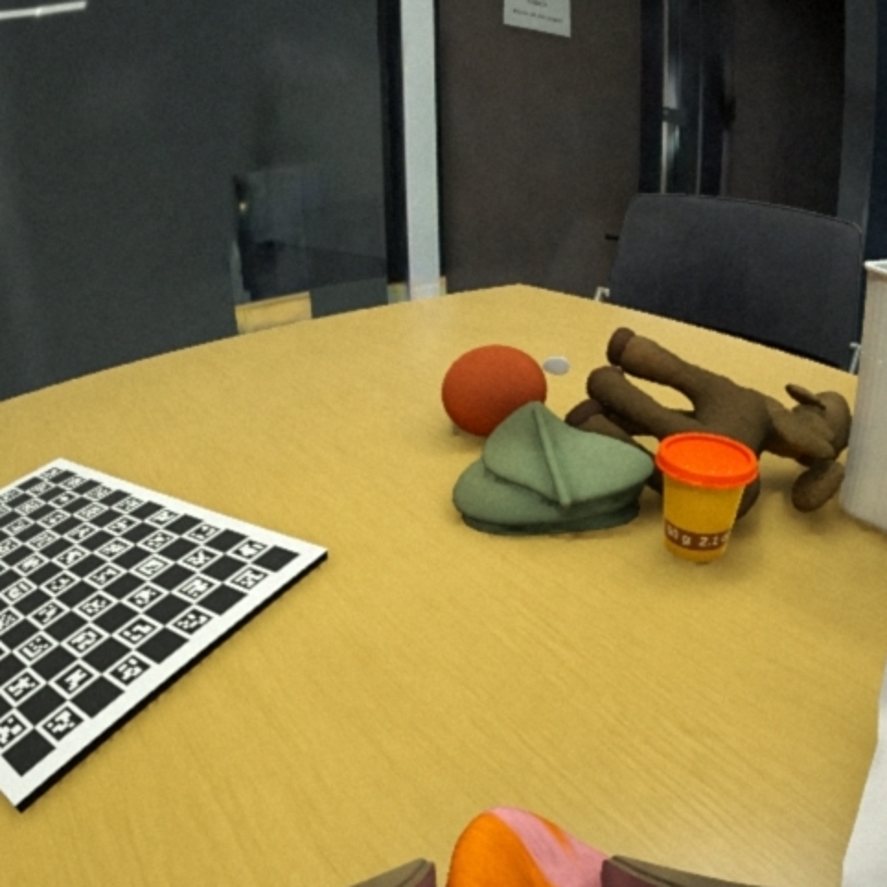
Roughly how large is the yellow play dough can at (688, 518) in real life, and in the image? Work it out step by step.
Real span ≈ 3.8 cm
Edges: (664, 515), (732, 526)
Apparent span = √((732 − 664)² + (526 − 515)²) = 69 px
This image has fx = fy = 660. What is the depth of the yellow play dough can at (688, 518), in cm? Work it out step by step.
Depth = focal length × real span / apparent span = 660 × 3.8 / 69 = 36.3 cm
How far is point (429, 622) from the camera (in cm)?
31.6
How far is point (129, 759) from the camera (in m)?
0.234
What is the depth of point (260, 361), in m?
0.721
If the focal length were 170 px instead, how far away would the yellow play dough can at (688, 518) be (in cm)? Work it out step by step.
Depth = focal length × real span / apparent span = 170 × 3.8 / 69 = 9.4 cm
